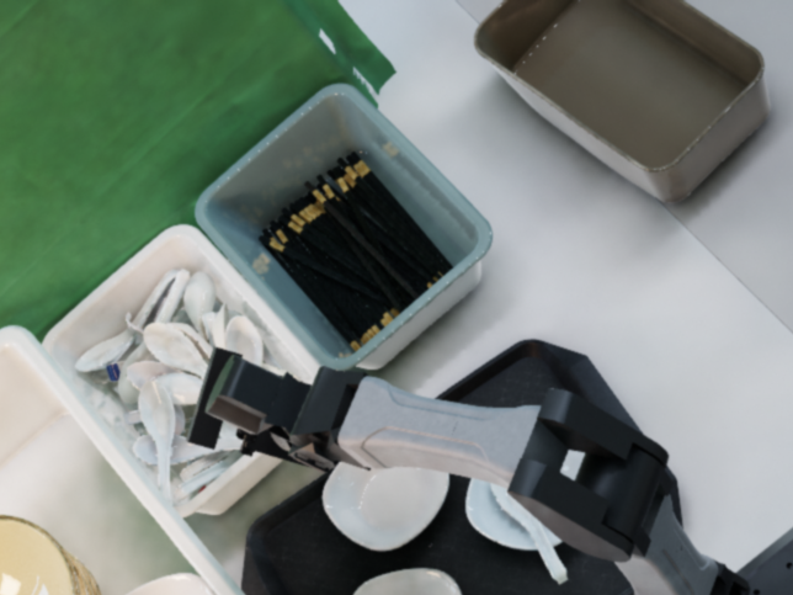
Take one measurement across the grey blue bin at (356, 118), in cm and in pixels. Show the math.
Physical size ≈ 23.1 cm
Opposite edges: (266, 302), (429, 160)
Size in pixels = √((429 - 266)² + (302 - 160)²) = 216 px
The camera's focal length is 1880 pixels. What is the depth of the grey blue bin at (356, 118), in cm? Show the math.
Distance from the camera = focal length × physical size / size in pixels = 1880 × 23.1 / 216 = 201.1 cm
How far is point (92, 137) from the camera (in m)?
1.978
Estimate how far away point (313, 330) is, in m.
2.004
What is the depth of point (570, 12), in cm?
211.6
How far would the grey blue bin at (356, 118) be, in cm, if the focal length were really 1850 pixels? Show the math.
Distance from the camera = focal length × physical size / size in pixels = 1850 × 23.1 / 216 = 197.8 cm
